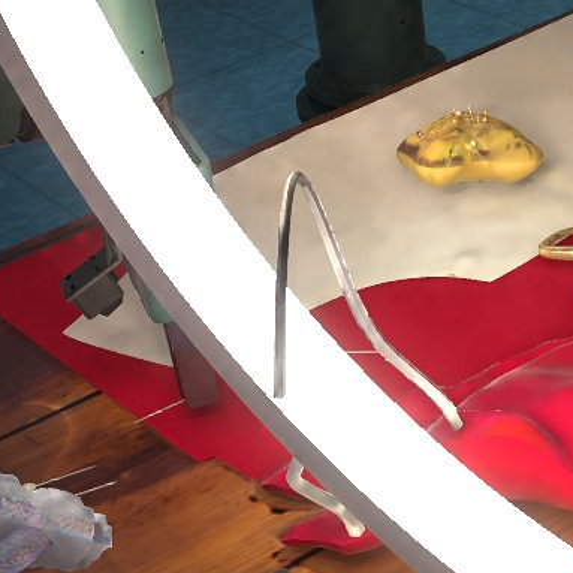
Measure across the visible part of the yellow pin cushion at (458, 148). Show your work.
Real size ≈ 9.1 cm
Opposite edges: (396, 152), (535, 144)
Size in the image = √((535 - 396)² + (152 - 144)²) = 139 px
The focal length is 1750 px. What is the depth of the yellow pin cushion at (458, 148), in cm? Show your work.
Distance = focal length · real size / size in the image = 1750 · 9.1 / 139 = 114.6 cm
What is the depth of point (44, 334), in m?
1.051
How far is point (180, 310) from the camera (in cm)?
66.8
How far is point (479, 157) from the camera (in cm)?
111.3
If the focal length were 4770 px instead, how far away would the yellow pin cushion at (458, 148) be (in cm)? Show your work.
Distance = focal length · real size / size in the image = 4770 · 9.1 / 139 = 312.3 cm
